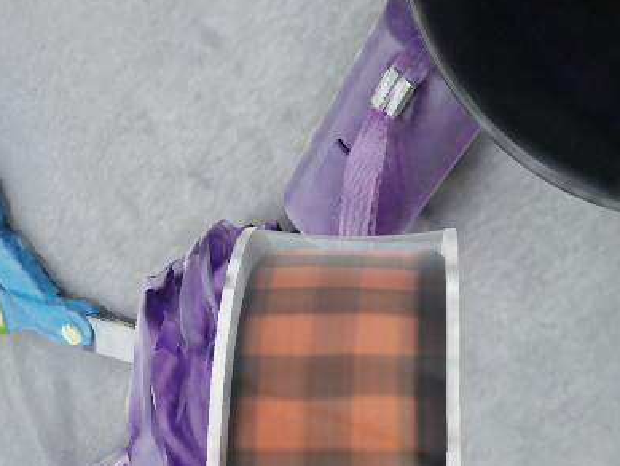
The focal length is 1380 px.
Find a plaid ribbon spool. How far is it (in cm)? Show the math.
Location: (372, 323)
Endpoints: (207, 465), (460, 465)
Size in the image = 460 - 207 = 253 px
True size: about 2.7 cm
Depth = focal length * true size / size in the image = 1380 * 2.7 / 253 = 14.7 cm
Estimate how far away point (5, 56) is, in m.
0.489
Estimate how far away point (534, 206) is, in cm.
38.9
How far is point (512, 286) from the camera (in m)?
0.410
